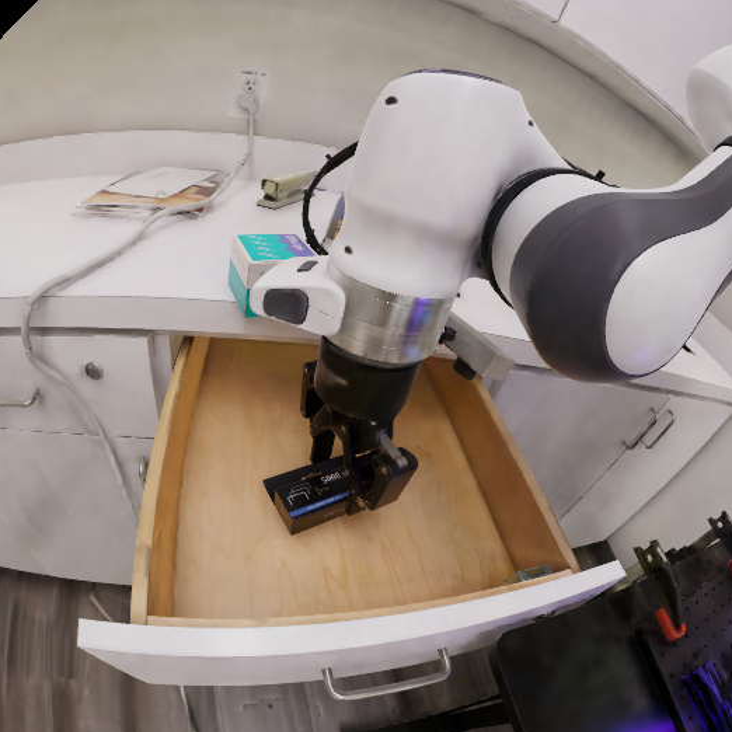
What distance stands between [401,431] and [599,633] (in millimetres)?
345

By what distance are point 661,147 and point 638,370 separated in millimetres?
1254

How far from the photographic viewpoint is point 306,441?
46.0 cm

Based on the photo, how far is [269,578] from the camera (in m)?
0.31

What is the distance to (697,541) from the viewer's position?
0.36m

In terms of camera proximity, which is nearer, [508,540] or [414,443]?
[508,540]

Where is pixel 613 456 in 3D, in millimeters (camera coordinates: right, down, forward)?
(547, 192, 723)

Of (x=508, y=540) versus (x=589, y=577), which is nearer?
(x=589, y=577)

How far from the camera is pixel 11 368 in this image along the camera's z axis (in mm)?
349

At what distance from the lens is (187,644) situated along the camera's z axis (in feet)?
0.56

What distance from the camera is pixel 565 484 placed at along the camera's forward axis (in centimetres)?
75.4

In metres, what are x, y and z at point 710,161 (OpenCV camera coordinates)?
(0.163, -0.111, 0.121)

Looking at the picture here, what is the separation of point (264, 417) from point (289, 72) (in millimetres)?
739

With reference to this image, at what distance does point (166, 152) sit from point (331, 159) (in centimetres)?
66.8

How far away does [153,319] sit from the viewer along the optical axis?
366 mm

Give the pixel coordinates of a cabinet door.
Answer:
(678, 441)

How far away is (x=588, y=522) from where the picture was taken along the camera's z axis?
37.75 inches

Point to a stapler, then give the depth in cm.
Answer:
[275, 198], 64.2 cm

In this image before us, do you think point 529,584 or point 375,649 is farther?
point 529,584
